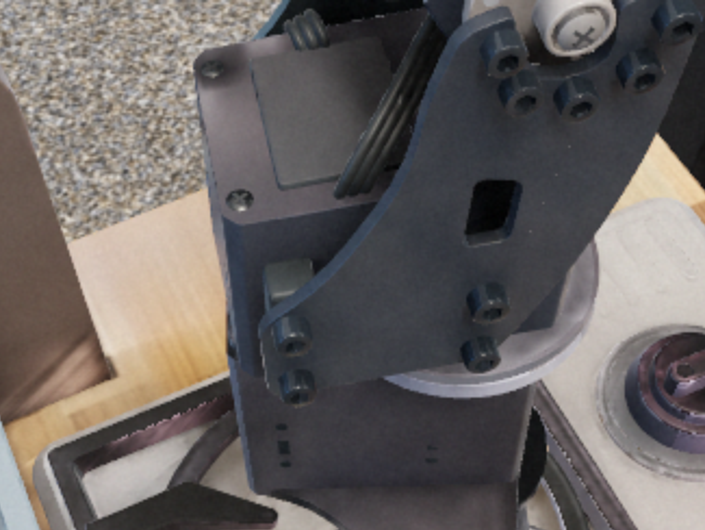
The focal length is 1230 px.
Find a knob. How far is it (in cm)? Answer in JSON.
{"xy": [686, 389], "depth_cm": 32.6}
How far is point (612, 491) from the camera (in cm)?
32.3
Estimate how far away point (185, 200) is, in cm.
41.4
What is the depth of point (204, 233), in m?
0.406
